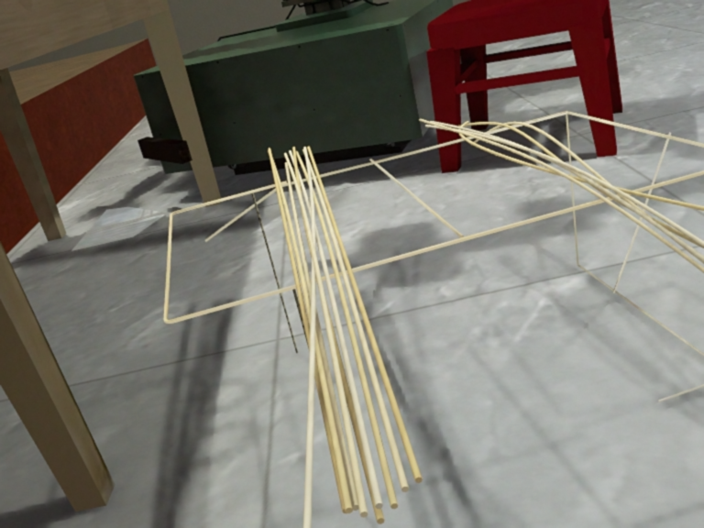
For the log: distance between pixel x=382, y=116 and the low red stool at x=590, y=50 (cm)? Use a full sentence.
Going straight from pixel x=382, y=116 to the low red stool at x=590, y=50 covers 35 cm.
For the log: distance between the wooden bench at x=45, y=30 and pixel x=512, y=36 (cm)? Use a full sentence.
Going straight from the wooden bench at x=45, y=30 to pixel x=512, y=36 covers 68 cm.
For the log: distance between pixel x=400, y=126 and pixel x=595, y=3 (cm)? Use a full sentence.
Going straight from pixel x=400, y=126 to pixel x=595, y=3 covers 36 cm.
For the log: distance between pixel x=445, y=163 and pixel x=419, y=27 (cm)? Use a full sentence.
Going straight from pixel x=445, y=163 to pixel x=419, y=27 covers 26 cm.
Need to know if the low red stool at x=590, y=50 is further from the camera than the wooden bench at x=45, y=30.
yes
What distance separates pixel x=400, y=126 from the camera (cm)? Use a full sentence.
From where the picture was taken, pixel x=400, y=126 is about 129 cm away.
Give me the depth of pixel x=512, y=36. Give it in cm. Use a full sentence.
The estimated depth of pixel x=512, y=36 from the camera is 115 cm.
